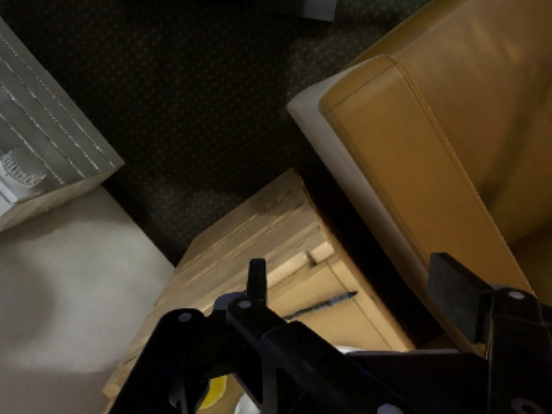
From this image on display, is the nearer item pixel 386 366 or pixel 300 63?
pixel 386 366

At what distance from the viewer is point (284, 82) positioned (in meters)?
1.03

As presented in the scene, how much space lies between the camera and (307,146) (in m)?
1.09

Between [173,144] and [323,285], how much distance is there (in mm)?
811

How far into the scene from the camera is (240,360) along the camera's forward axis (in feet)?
0.36

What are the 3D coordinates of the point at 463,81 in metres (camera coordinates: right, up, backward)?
(0.330, 0.222, -0.616)

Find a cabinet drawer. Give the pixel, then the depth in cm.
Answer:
(228,251), 67.3 cm

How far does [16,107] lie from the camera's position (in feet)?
2.16

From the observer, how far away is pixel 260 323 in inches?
3.91

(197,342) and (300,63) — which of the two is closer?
(197,342)

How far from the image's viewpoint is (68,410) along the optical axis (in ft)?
1.72

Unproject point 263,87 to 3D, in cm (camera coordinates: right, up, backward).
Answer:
(-4.0, 36.3, -103.5)

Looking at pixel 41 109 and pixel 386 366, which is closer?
pixel 386 366

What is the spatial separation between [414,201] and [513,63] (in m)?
0.39

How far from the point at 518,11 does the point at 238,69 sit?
680 millimetres

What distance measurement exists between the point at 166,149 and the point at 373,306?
2.813 ft

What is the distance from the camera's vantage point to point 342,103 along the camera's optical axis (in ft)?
1.30

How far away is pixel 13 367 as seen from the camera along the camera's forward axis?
1.612 ft
